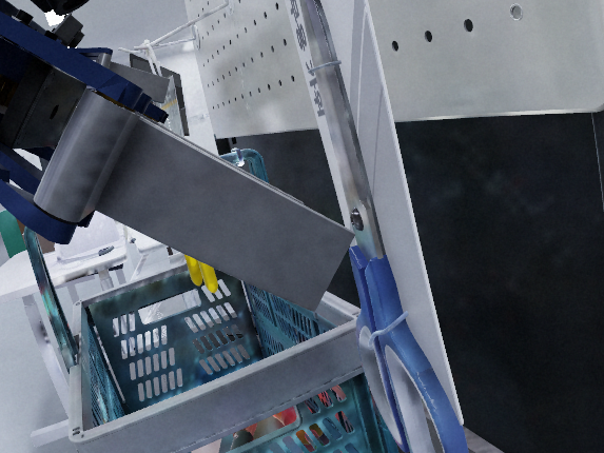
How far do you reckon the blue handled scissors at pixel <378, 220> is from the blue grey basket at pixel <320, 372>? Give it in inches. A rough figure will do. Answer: roughly 7 in
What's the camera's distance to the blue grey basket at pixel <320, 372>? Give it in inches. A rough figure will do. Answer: roughly 12 in
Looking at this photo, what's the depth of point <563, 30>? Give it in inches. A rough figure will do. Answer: roughly 6 in
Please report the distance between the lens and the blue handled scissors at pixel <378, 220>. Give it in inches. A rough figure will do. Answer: roughly 6 in
